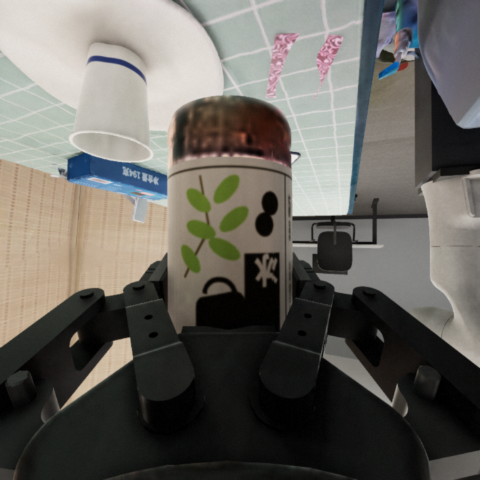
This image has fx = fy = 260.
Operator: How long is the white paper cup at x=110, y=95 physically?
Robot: approximately 4.0 inches
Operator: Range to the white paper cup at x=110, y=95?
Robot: approximately 8.6 inches
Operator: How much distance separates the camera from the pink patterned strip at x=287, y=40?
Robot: approximately 8.5 inches
